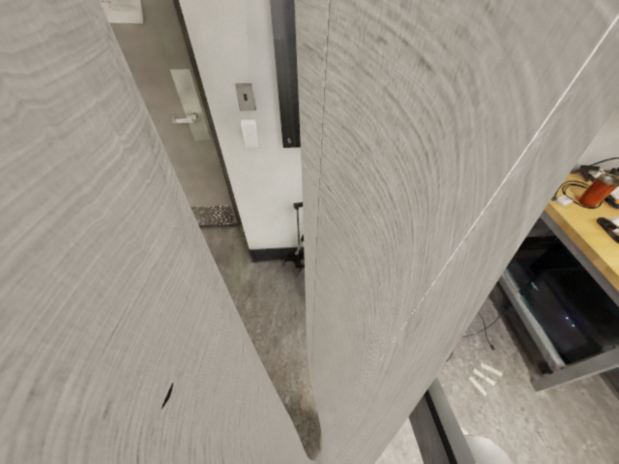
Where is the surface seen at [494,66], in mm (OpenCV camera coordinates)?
(27, -24, 39)

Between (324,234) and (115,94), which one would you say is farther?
(324,234)

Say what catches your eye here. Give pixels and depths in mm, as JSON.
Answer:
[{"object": "orange-brown tumbler", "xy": [589, 197], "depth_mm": 1284}]

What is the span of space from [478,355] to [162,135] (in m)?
2.32

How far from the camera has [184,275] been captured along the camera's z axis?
98 mm

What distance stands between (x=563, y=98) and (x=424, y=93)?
0.05m

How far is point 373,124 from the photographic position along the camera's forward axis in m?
0.09

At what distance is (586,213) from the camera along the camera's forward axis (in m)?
1.29

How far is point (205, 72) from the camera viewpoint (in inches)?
41.82

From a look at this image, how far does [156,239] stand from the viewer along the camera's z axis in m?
0.08

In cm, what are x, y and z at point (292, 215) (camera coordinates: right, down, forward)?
(-10.6, -10.6, 168.2)

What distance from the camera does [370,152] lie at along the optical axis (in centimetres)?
9.9

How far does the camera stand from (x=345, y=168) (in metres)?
0.12

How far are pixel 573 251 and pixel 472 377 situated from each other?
2.758 ft

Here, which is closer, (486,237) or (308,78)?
(486,237)

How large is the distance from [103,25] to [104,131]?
2.5cm

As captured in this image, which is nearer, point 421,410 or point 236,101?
point 421,410

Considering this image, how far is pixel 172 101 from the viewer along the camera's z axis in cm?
150.7
